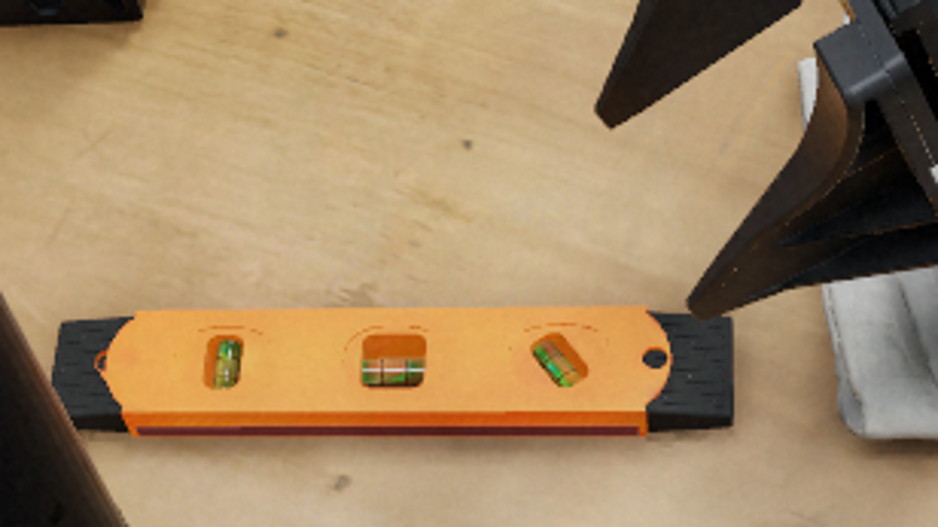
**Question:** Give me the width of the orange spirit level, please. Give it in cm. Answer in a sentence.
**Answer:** In reality, the orange spirit level is 4.4 cm wide.

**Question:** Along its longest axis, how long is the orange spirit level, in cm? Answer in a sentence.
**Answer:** The overall length of the orange spirit level works out to 23.2 cm.

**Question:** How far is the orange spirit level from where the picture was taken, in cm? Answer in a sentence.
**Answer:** The camera is separated from the orange spirit level by 66.4 cm.

